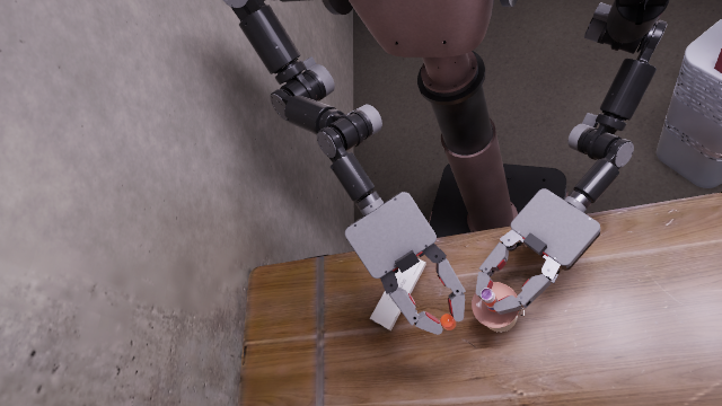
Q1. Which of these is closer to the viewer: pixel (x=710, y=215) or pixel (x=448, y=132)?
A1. Pixel (x=710, y=215).

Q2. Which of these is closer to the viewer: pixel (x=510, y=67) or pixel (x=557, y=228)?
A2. Pixel (x=557, y=228).

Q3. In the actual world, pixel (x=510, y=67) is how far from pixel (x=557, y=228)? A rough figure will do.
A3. 171 centimeters.

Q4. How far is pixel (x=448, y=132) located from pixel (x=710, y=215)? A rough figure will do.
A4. 62 centimeters.

